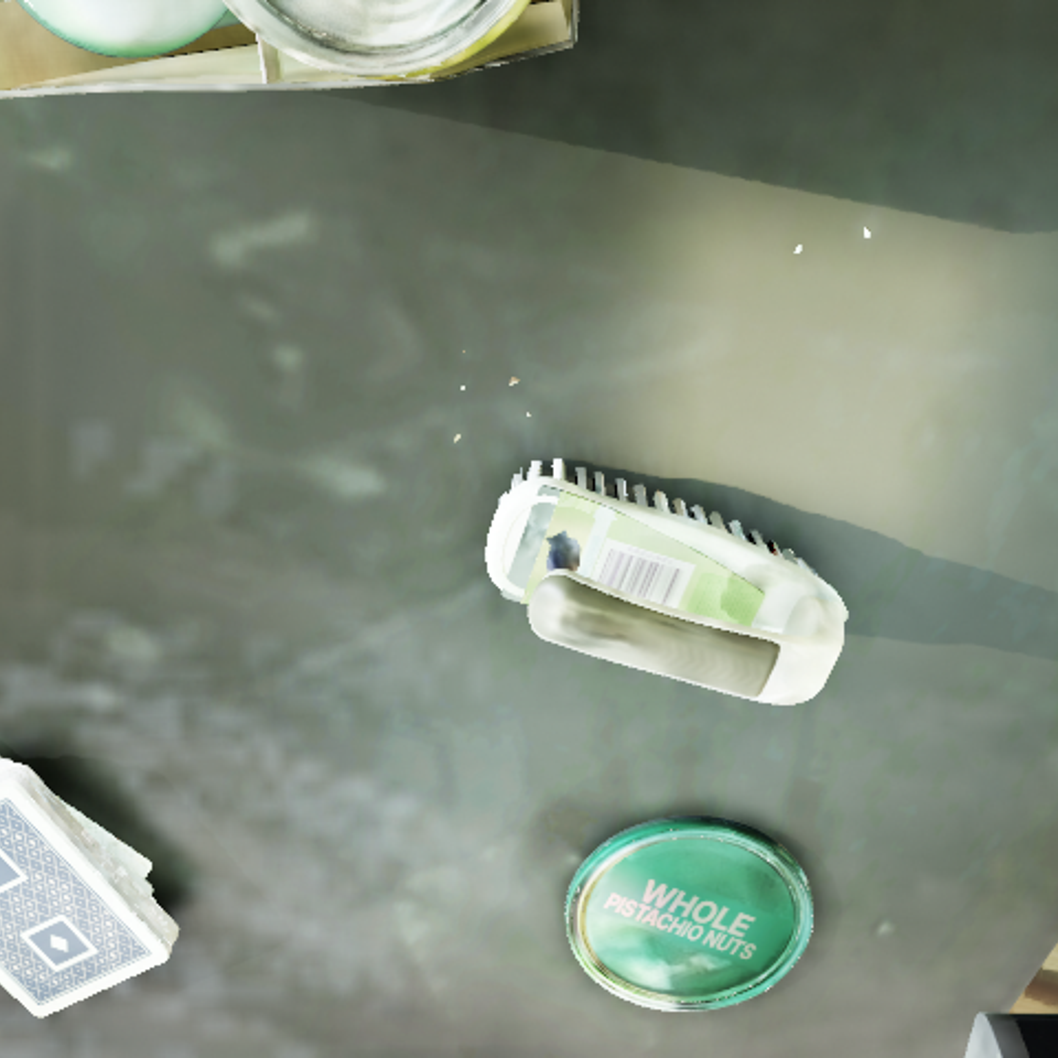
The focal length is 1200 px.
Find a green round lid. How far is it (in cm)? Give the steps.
Pixel: (633, 920)
Edge pixels: (564, 913), (812, 913)
Size in the image = 812 - 564 = 248 px
True size ≈ 8.8 cm
Depth = focal length * true size / size in the image = 1200 * 8.8 / 248 = 42.6 cm
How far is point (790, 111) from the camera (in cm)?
31.5
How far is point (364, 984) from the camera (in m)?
0.456
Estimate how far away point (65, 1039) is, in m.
0.474
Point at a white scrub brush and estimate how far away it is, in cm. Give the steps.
Pixel: (552, 532)
Edge pixels: (492, 528), (841, 645)
Size in the image = sqrt((841 - 492)^2 + (645 - 528)^2) = 368 px
True size ≈ 10.1 cm
Depth = focal length * true size / size in the image = 1200 * 10.1 / 368 = 32.9 cm
